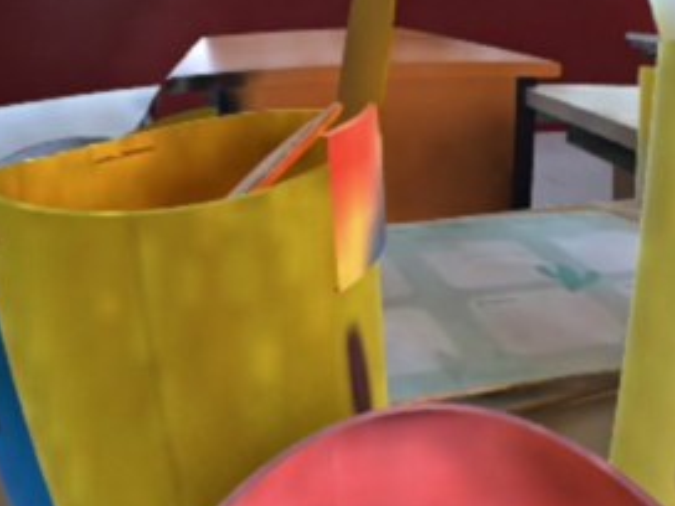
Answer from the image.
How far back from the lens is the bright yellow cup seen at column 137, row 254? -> About 4 inches
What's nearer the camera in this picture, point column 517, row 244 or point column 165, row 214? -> Point column 165, row 214
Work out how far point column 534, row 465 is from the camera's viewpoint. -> About 4 inches
